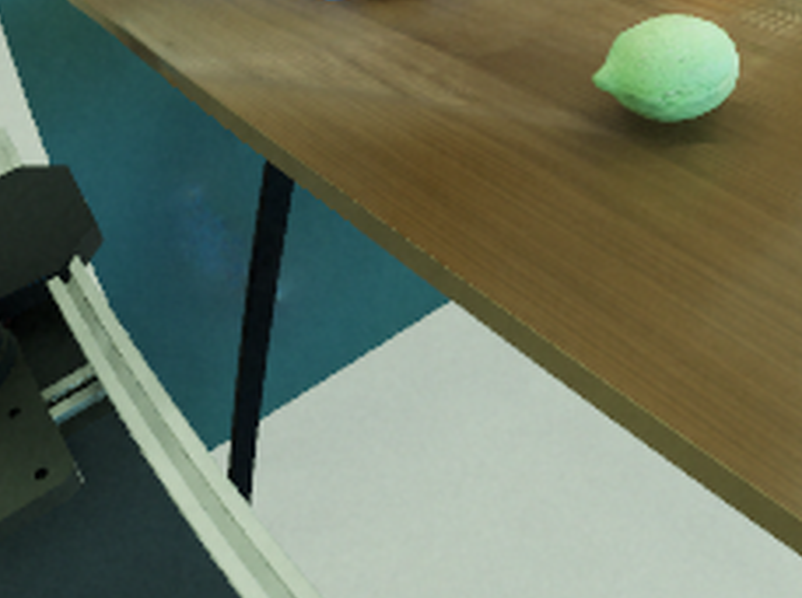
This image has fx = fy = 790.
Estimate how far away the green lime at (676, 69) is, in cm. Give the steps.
Physical size ~ 4.9 cm
Edge pixels: (620, 36), (724, 98)
Apparent size = sqrt((724 - 620)**2 + (98 - 36)**2) = 121 px
Distance from the camera = focal length * physical size / apparent size = 790 * 4.9 / 121 = 32.0 cm
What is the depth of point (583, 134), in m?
0.318
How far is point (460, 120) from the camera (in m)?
0.329
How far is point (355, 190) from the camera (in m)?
0.292
